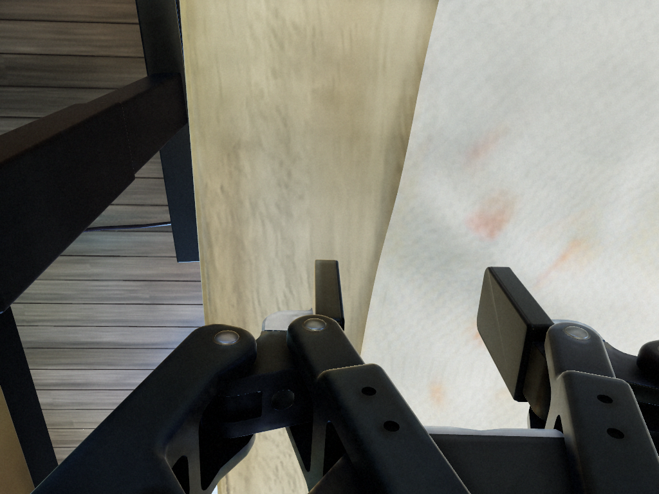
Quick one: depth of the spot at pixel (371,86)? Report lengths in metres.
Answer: Maybe 0.201 metres.
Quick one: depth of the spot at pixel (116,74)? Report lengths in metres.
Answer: Maybe 1.046 metres.
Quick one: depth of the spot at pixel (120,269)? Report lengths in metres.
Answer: Maybe 1.201 metres.
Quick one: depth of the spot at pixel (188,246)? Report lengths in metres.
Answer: Maybe 1.065 metres.
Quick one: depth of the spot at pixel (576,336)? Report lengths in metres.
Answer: Maybe 0.122 metres.
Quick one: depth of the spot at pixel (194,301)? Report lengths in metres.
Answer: Maybe 1.239 metres.
